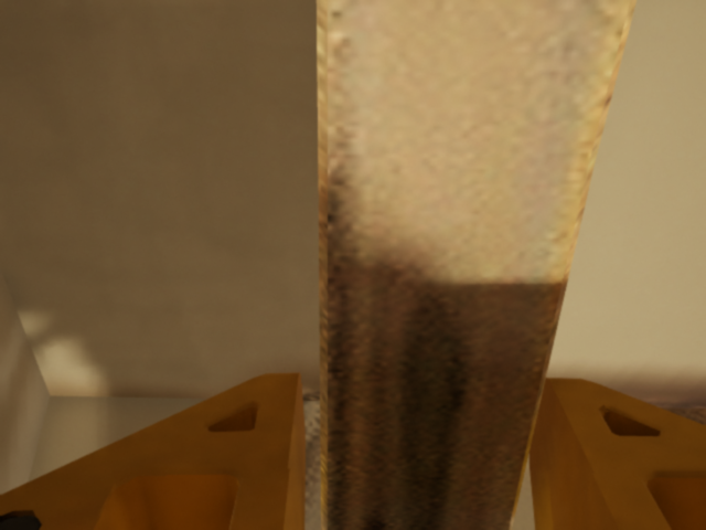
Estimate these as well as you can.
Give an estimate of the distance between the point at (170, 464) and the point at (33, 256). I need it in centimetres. From the point at (170, 464) to the point at (33, 256) it is 10.5 cm.
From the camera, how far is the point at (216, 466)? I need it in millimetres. From the lens, the point at (216, 466) is about 73 mm away.
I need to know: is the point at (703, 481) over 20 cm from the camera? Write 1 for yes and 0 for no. 0
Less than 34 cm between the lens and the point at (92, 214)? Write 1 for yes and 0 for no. 1
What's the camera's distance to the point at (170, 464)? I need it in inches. Measured from the camera, the point at (170, 464) is 2.9 in away.
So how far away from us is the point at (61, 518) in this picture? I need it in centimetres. In camera coordinates, the point at (61, 518) has a depth of 6.6 cm.
